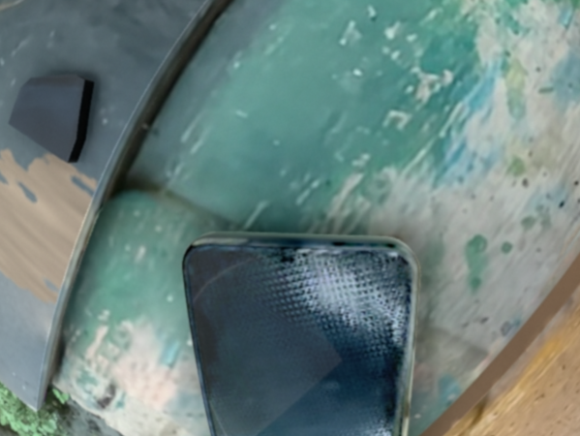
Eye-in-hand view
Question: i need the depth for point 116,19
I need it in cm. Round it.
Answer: Roughly 11 cm from the viewpoint.

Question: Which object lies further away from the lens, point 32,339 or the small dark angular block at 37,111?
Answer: Point 32,339 is deeper.

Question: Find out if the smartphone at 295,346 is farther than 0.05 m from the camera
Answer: yes

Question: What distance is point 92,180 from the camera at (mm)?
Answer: Its depth is about 116 mm.

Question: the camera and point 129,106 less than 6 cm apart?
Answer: no

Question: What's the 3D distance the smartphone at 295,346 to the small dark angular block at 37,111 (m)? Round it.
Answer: Approximately 0.13 m.

